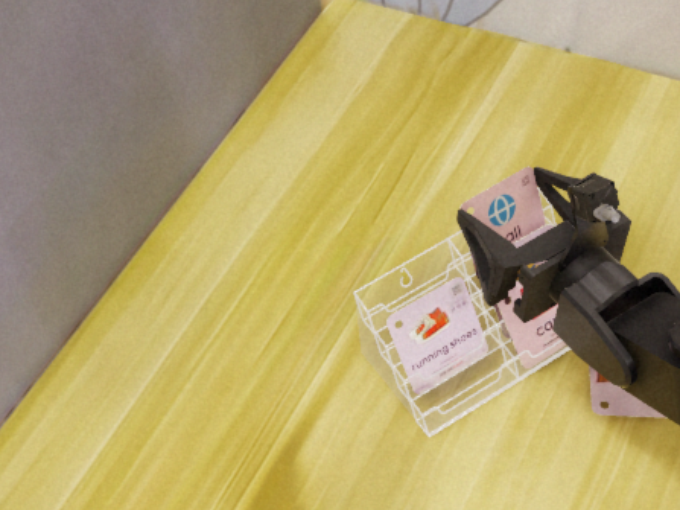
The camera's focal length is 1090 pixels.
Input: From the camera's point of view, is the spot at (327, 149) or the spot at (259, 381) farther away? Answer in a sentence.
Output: Looking at the spot at (259, 381) and the spot at (327, 149), the one further back is the spot at (327, 149).
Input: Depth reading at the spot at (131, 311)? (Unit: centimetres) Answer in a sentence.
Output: In camera coordinates, the spot at (131, 311) has a depth of 103.7 cm.
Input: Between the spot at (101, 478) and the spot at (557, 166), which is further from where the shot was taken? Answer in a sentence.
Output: Of the two, the spot at (557, 166) and the spot at (101, 478), the farther is the spot at (557, 166).
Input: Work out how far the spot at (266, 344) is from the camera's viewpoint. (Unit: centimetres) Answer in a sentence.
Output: Relative to the camera, the spot at (266, 344) sits at a depth of 100.1 cm.
